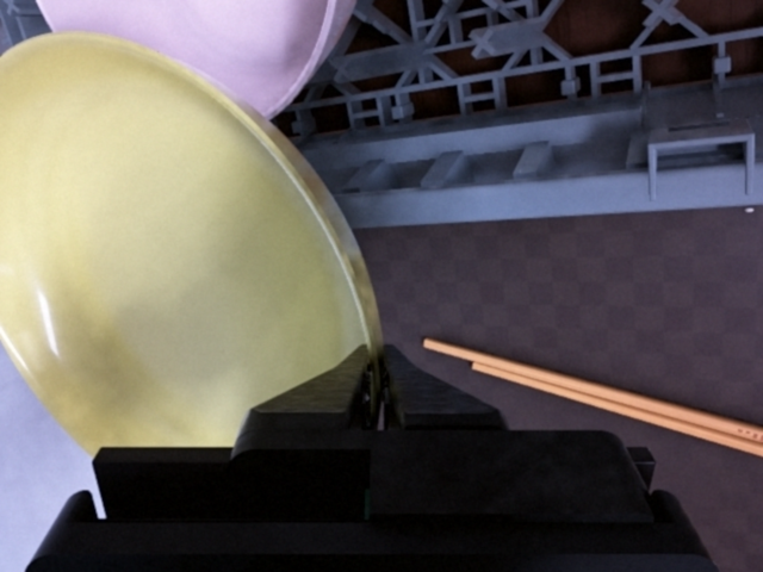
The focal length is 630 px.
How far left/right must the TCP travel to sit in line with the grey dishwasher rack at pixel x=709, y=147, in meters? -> 0.106 m right, roughly.
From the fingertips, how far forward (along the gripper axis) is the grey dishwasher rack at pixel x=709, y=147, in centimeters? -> Something like 3.6 cm.
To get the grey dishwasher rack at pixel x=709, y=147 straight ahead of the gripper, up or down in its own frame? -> Go up.
